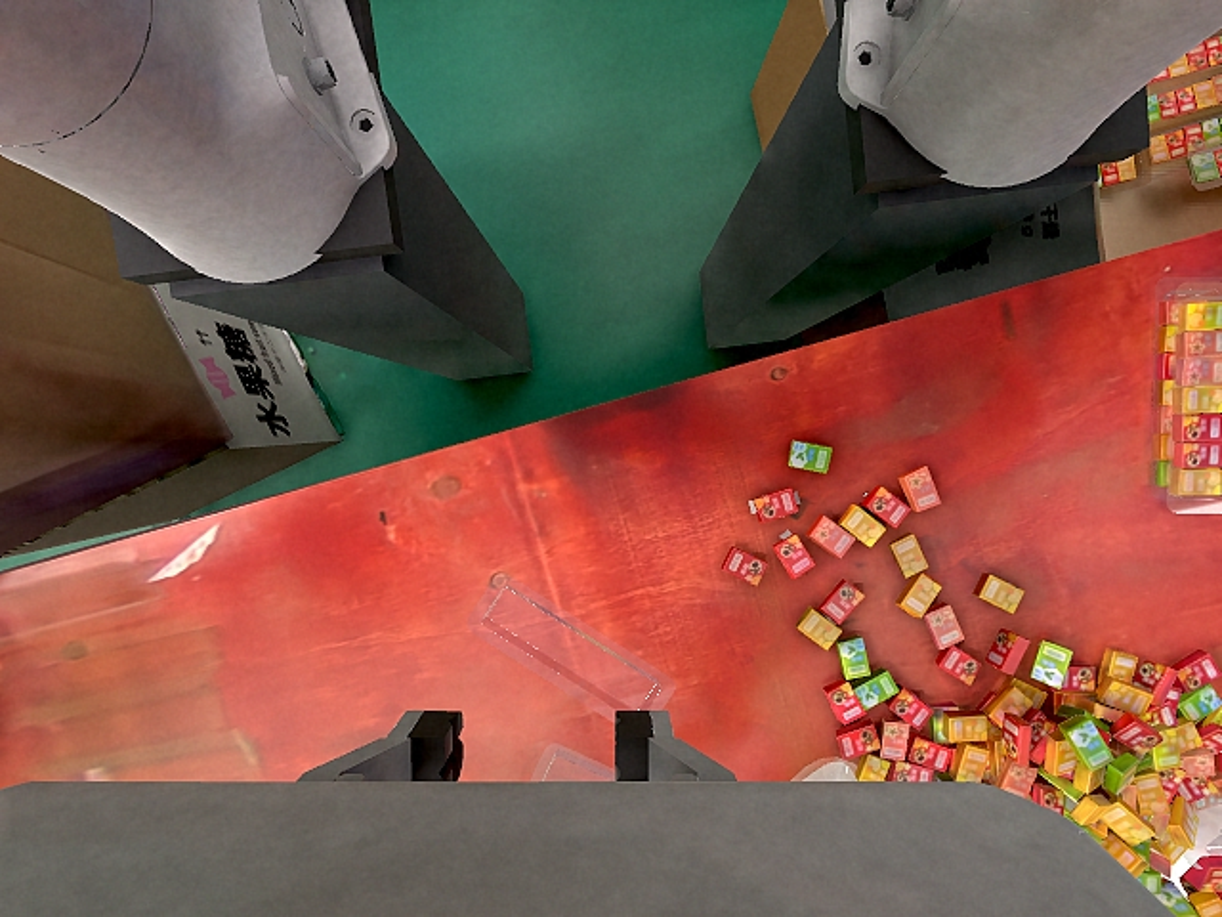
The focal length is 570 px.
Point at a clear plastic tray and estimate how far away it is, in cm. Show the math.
Pixel: (533, 646)
Edges: (552, 683), (588, 626)
Size in the image = √((588 − 552)² + (683 − 626)²) = 67 px
Actual size ≈ 4.4 cm
Depth = focal length × actual size / size in the image = 570 × 4.4 / 67 = 37.4 cm
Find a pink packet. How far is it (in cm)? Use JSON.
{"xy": [825, 533], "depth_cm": 36.9}
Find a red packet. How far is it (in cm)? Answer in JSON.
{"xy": [1016, 746], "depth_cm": 35.2}
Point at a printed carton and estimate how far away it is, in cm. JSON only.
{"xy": [268, 417], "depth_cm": 86.3}
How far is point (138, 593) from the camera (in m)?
0.382
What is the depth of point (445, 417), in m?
1.057
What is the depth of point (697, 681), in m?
0.383
